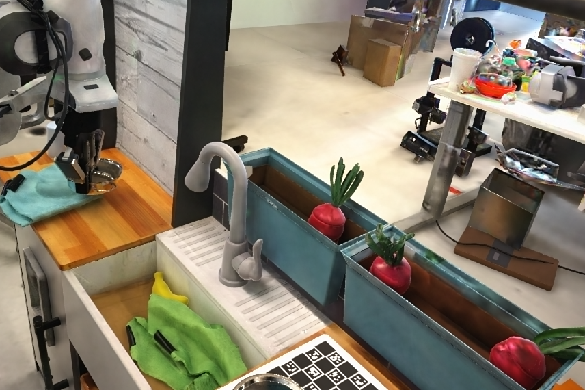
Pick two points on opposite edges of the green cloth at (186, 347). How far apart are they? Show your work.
Physical size ~ 10.1 cm
Endpoints: (166, 383), (202, 319)
Size in the image = sqrt((202 - 166)**2 + (383 - 319)**2) = 73 px
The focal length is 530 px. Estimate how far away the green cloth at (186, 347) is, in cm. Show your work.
Depth = focal length * physical size / size in the image = 530 * 10.1 / 73 = 73.3 cm
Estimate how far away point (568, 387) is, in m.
1.45
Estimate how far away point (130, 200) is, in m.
1.00
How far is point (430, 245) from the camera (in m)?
1.99
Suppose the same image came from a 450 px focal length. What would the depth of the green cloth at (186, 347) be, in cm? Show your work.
Depth = focal length * physical size / size in the image = 450 * 10.1 / 73 = 62.3 cm
